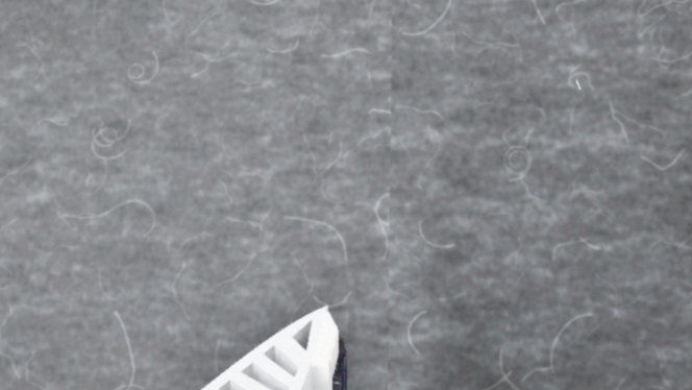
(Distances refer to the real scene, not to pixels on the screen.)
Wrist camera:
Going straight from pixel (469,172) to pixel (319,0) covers 0.037 metres.
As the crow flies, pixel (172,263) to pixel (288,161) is 0.024 metres.
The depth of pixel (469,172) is 0.141 metres.
